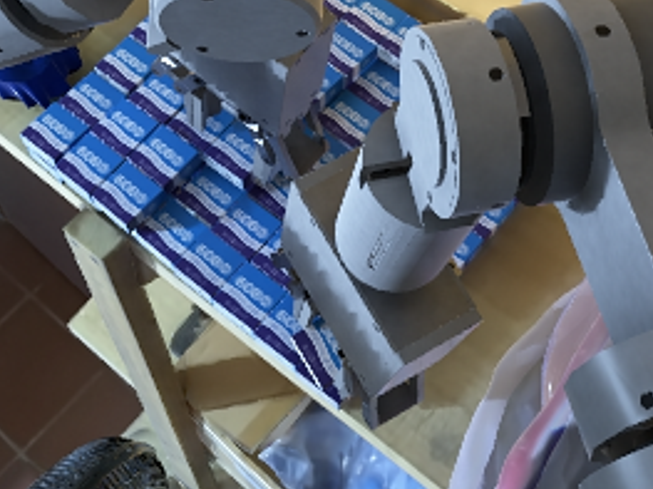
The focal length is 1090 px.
The depth of the stacked blue box at (122,125) is 75.0 centimeters.
From the viewpoint of this photo, the spot at pixel (450,410) is 68.8 centimeters away.
Looking through the camera, the spot at pixel (13,368) is about 232.1 centimeters away.
